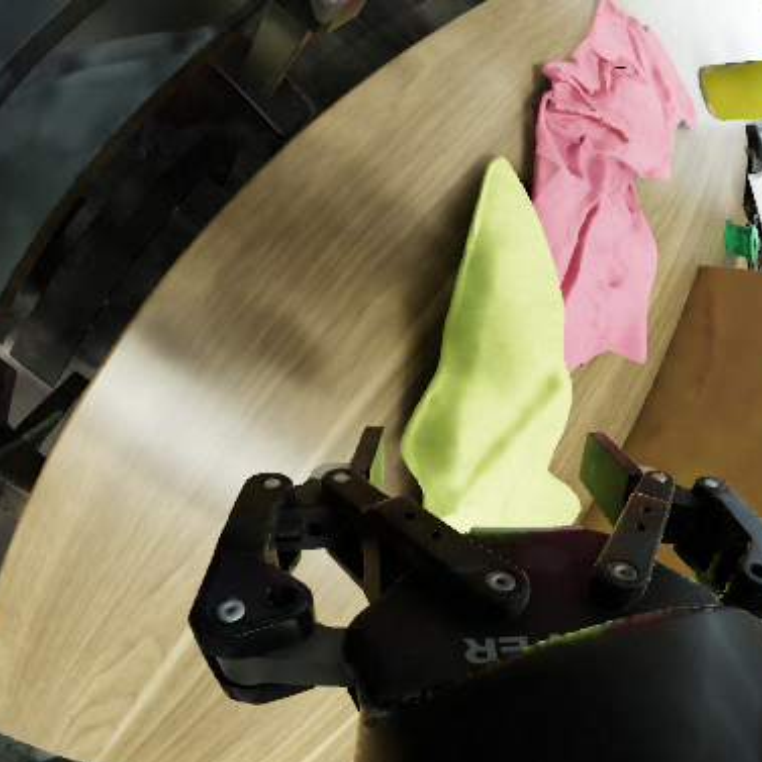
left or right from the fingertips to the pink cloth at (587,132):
right
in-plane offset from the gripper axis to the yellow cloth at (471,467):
left 0 millimetres / down 27 millimetres
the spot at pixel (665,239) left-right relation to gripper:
right
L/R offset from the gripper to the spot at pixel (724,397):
right 247 millimetres
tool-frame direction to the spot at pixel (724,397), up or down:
down
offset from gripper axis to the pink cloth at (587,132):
right 83 millimetres / up 162 millimetres
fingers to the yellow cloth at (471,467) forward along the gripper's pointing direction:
23 millimetres
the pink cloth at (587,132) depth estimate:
218 millimetres
